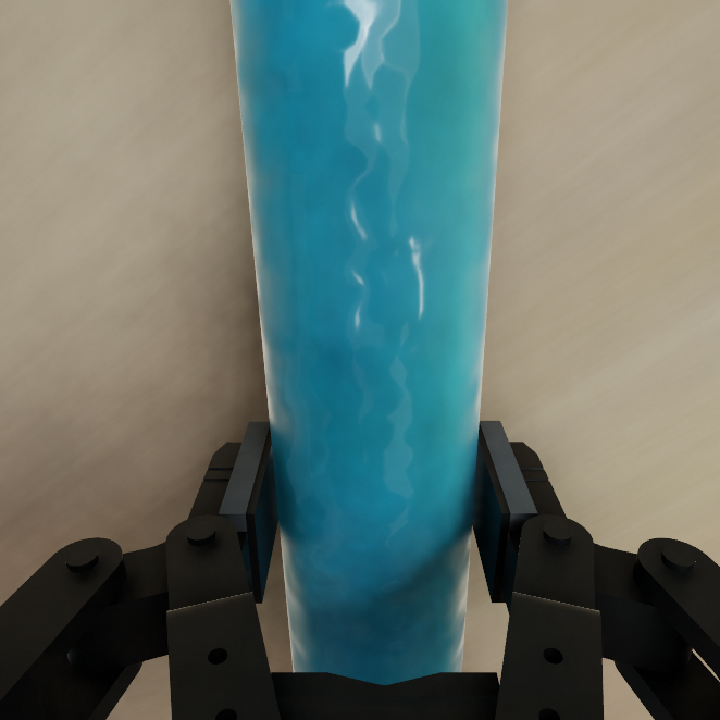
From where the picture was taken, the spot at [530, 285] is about 168 millimeters away.
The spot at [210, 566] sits 102 millimeters from the camera.
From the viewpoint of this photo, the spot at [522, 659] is 80 millimeters away.
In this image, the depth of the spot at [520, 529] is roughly 117 millimeters.
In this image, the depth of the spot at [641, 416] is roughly 184 millimeters.
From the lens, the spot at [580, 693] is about 76 millimeters away.
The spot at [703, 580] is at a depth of 99 millimeters.
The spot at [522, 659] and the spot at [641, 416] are 123 millimeters apart.
